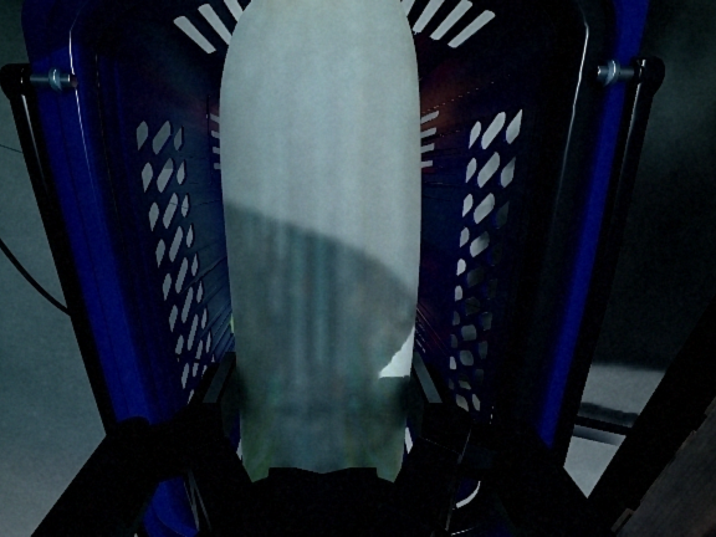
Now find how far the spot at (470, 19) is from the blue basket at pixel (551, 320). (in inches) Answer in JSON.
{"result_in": 7.9}
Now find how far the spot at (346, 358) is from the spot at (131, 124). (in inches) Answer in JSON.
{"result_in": 8.2}
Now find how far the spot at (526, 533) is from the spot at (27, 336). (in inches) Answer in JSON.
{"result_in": 31.0}
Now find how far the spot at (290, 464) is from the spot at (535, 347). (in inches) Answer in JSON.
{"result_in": 7.2}
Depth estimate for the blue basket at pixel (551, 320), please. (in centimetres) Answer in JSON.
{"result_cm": 24.6}
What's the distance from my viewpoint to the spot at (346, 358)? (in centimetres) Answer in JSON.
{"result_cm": 12.1}
